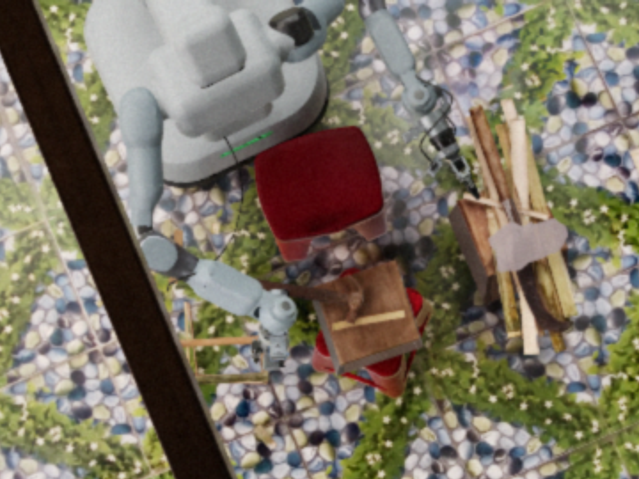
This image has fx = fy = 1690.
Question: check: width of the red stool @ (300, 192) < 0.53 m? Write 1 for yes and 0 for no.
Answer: 1

